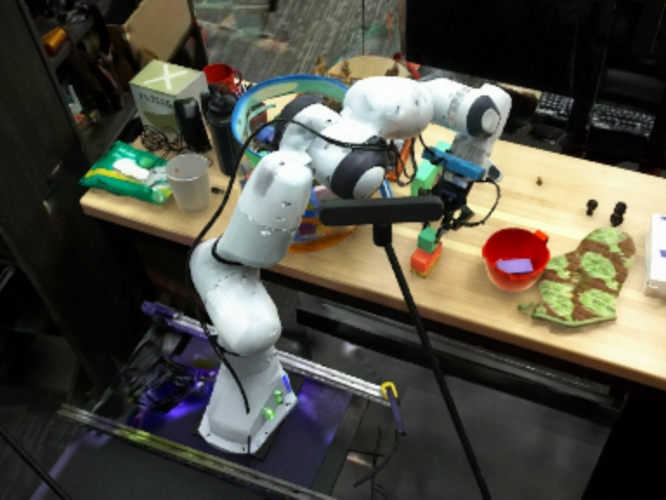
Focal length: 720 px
Report the depth value at the red bowl at column 535, row 245. In m, please. Number only.
1.57

Which is closer to the camera if you compare the white cup at column 186, row 183 and pixel column 266, row 384?
pixel column 266, row 384

how far away is pixel column 488, row 254 from the camera in this shot
In m, please. Number only.
1.58

What depth would a depth sensor at the camera report for pixel column 571, row 302, in m? Number only.
1.50

